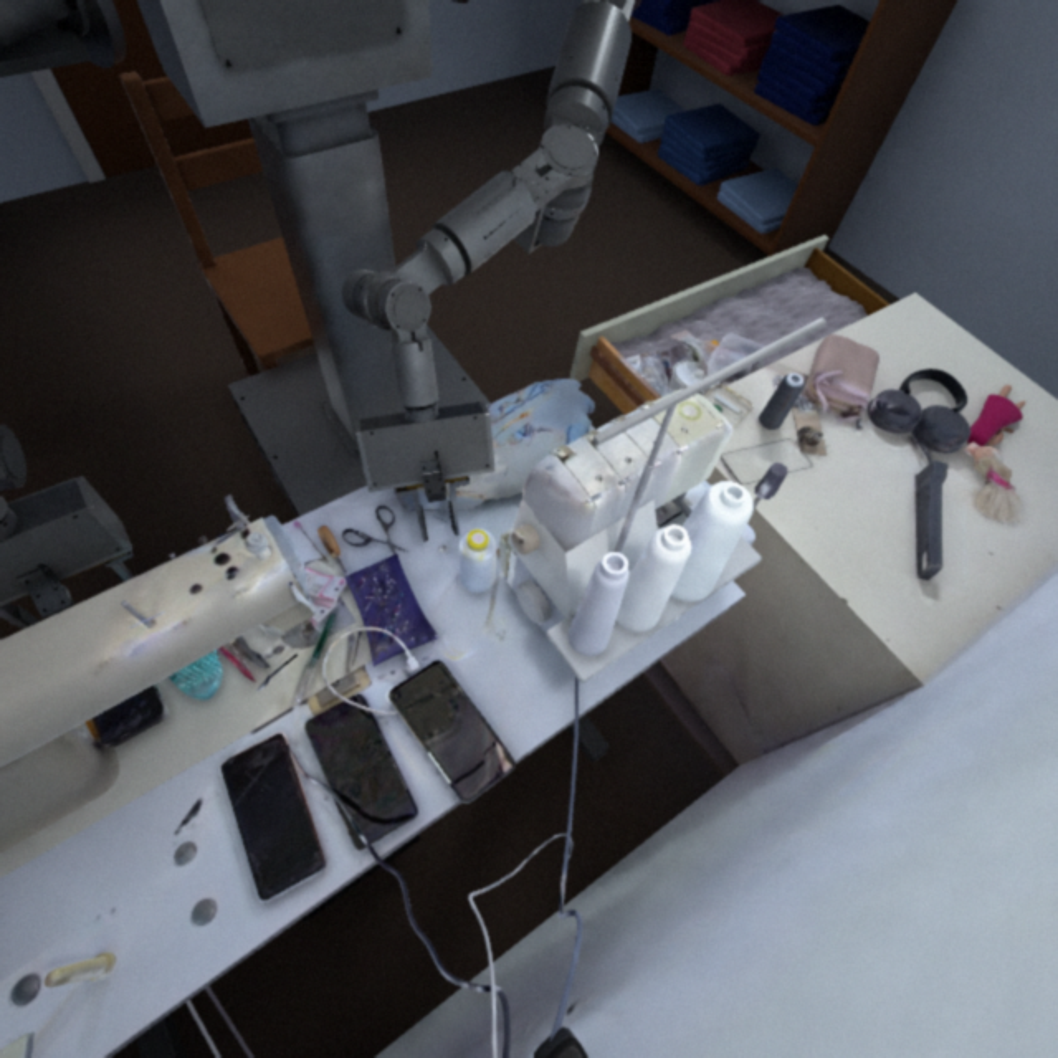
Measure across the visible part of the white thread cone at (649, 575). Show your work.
Real size ~ 4.5 cm
Endpoints: (633, 568), (674, 587)
Size in pixels = sqrt((674 - 633)**2 + (587 - 568)**2) = 45 px
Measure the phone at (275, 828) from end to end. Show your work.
Real size ~ 16.2 cm
Endpoints: (251, 746), (293, 887)
Size in pixels = sqrt((293 - 251)**2 + (887 - 746)**2) = 147 px
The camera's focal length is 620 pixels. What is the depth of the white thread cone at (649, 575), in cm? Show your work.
Depth = focal length * real size / size in pixels = 620 * 4.5 / 45 = 62.0 cm
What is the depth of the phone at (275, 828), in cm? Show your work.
Depth = focal length * real size / size in pixels = 620 * 16.2 / 147 = 68.3 cm
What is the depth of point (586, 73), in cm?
84.5
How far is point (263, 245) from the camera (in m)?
1.681
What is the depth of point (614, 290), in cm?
240.1
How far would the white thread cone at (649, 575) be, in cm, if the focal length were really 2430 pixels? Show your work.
Depth = focal length * real size / size in pixels = 2430 * 4.5 / 45 = 243.0 cm
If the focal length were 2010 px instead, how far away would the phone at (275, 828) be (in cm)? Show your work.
Depth = focal length * real size / size in pixels = 2010 * 16.2 / 147 = 221.5 cm
